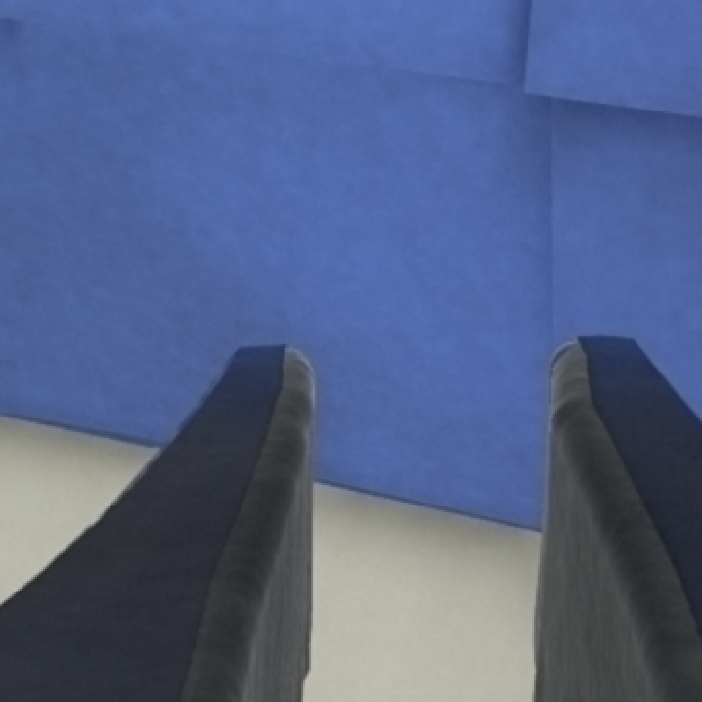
Along the camera's viewing axis, the point at column 378, row 622 is 0.259m out.
Between the point at column 131, row 681 and the point at column 378, row 394, the greater distance from the camera belongs to the point at column 378, row 394.
From the lens, the point at column 108, row 61 is about 0.212m away.
The estimated depth of the point at column 149, row 511 from the camera is 0.095m.
Depth comparison of the point at column 73, row 243 and the point at column 663, row 180: the farther is the point at column 73, row 243.
The estimated distance from the point at column 108, row 61 to the point at column 663, row 180 is 0.071m.
